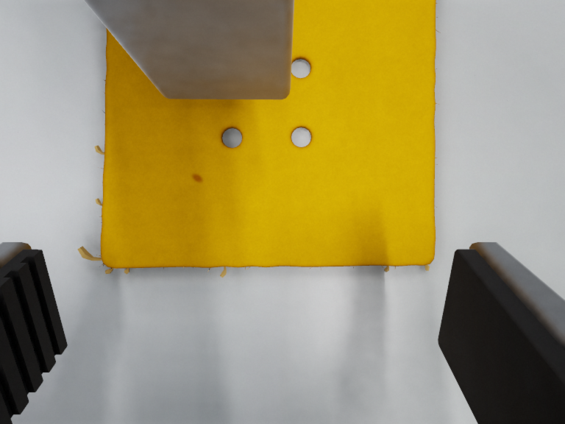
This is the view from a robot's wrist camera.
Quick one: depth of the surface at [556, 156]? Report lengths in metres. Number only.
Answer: 0.122
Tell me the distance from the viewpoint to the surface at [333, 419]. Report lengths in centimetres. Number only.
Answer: 12.1
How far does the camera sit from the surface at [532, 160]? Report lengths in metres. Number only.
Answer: 0.122
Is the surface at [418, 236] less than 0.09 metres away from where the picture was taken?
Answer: no
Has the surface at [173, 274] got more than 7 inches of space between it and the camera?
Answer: no
